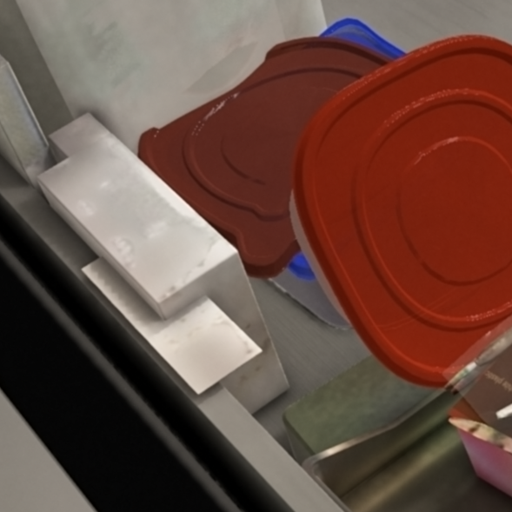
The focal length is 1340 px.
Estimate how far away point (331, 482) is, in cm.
68.3
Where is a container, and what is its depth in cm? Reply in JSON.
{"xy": [213, 320], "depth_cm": 70.2}
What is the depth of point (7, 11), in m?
0.84
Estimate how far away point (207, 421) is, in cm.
67.4
